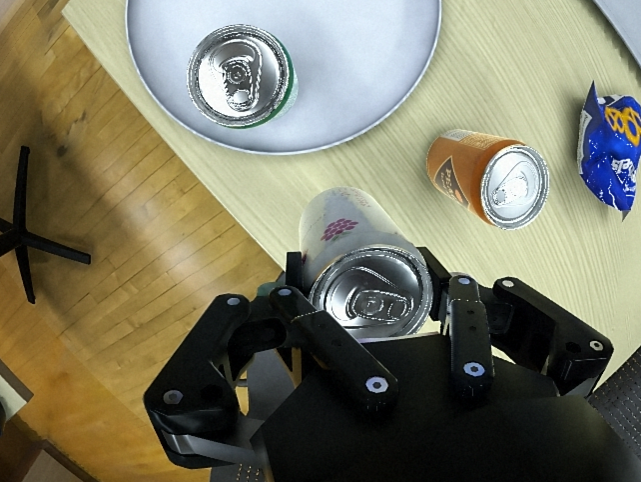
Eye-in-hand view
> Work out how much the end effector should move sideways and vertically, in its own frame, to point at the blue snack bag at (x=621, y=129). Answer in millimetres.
right by 269, up by 85
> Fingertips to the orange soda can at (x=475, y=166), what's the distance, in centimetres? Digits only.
9.5
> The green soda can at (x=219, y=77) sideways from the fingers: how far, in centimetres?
left by 7.0
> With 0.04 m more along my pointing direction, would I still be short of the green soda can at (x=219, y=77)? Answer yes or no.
no
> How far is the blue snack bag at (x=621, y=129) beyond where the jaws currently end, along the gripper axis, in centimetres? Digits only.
5.8
